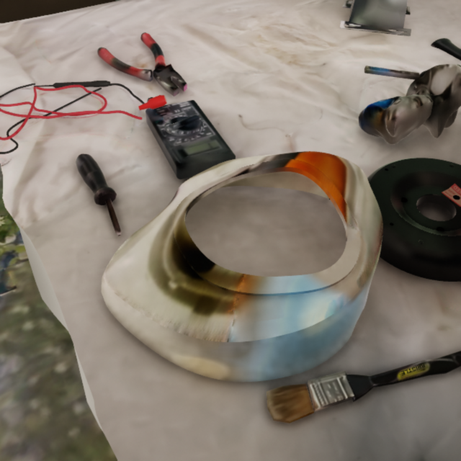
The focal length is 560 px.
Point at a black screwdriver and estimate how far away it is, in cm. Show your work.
Position in the image: (99, 185)
Endpoints: (93, 198), (110, 188)
Apparent size = √((110 - 93)² + (198 - 188)²) = 20 px
Real size ≈ 2.2 cm
Distance = focal length × real size / apparent size = 560 × 2.2 / 20 = 61.6 cm
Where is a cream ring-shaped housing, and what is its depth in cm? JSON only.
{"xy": [190, 333], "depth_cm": 44.4}
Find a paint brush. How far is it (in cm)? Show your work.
Position in the image: (288, 406)
Endpoints: (268, 410), (427, 359)
Apparent size = √((427 - 268)² + (410 - 359)²) = 167 px
Real size ≈ 14.6 cm
Distance = focal length × real size / apparent size = 560 × 14.6 / 167 = 49.0 cm
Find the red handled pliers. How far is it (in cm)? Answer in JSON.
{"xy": [166, 74], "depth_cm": 78.6}
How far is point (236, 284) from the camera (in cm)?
46.6
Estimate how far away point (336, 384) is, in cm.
46.0
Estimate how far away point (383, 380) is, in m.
0.464
